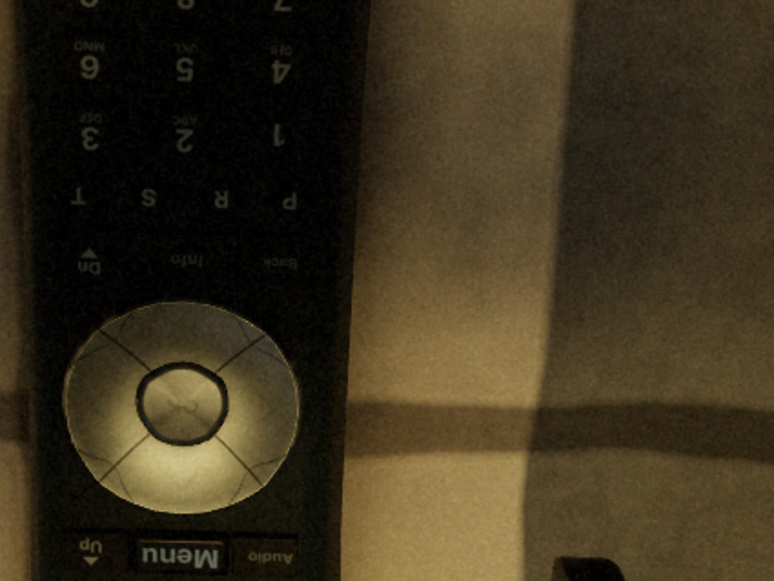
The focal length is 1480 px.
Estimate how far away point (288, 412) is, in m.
0.21
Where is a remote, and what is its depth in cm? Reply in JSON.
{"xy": [212, 501], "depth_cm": 21.4}
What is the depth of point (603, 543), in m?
0.24
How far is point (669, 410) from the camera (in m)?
0.23
